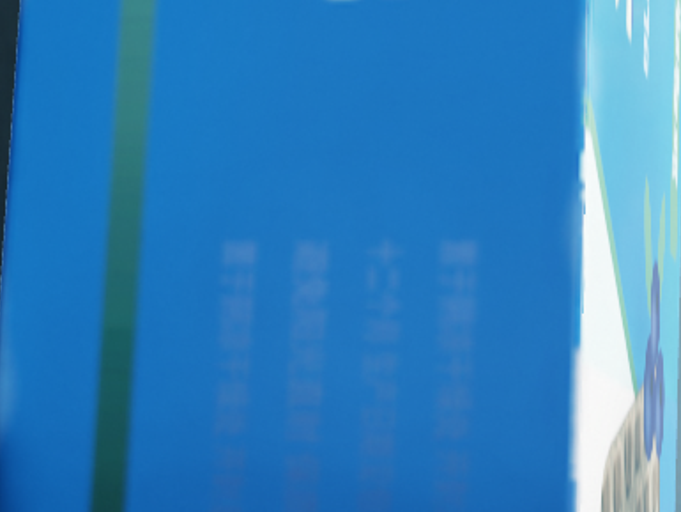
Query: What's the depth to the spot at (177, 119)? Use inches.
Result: 5.1
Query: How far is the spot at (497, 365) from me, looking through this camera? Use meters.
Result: 0.118
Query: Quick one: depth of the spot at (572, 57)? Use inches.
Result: 4.7
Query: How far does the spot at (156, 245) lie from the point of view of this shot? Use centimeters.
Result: 12.8
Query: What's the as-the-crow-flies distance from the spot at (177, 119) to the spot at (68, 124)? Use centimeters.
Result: 1.0
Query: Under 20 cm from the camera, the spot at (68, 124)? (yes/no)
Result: yes
